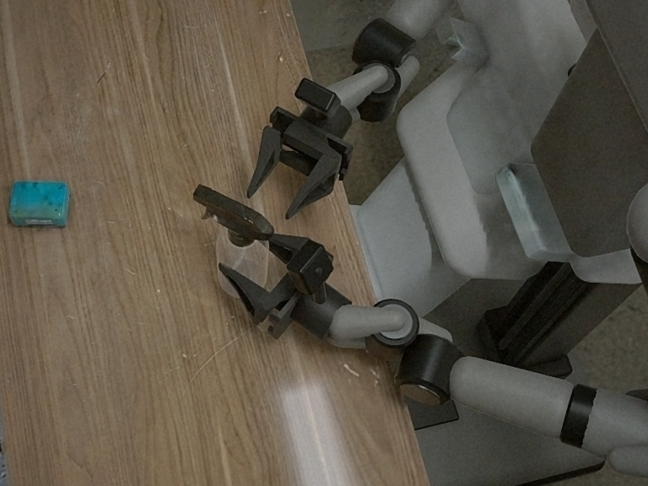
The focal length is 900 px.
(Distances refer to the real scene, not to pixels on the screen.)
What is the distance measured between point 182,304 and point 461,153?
0.52 metres

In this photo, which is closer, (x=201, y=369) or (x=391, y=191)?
(x=201, y=369)

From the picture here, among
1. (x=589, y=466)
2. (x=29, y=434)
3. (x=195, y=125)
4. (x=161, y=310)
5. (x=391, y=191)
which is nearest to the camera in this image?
(x=29, y=434)

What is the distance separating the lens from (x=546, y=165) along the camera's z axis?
1.09 m

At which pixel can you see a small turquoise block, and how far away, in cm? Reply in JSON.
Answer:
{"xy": [48, 201], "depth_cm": 108.8}

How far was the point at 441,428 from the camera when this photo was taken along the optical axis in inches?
68.49

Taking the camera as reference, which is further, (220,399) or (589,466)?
(589,466)

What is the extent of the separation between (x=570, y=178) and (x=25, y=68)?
28.45 inches

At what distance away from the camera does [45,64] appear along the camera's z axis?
120.8 centimetres

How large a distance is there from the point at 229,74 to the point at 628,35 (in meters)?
0.58

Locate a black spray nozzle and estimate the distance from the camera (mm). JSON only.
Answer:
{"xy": [238, 228], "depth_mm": 951}

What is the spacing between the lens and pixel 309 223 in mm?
1141

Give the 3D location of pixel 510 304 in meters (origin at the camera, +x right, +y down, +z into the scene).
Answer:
(0.330, 0.109, 1.617)

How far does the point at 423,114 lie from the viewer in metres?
1.44

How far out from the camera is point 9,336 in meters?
1.05

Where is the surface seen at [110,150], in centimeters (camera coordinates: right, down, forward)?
(-27.8, -12.0, 116.1)

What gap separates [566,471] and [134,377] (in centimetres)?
103.8

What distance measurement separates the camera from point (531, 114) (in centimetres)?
126.6

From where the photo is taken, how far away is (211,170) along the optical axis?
3.810ft
